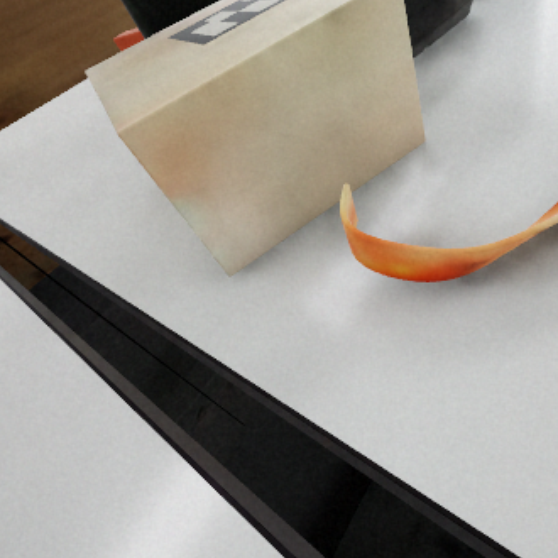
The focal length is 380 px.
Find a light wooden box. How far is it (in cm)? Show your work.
Location: (237, 142)
Edges: (150, 177), (410, 41)
Apparent size = √((410 - 150)² + (177 - 41)²) = 293 px
Actual size ≈ 9.7 cm
Depth = focal length · actual size / apparent size = 380 · 9.7 / 293 = 12.6 cm
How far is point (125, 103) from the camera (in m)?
0.115
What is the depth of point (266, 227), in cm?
13.5
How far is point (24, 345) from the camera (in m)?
0.135
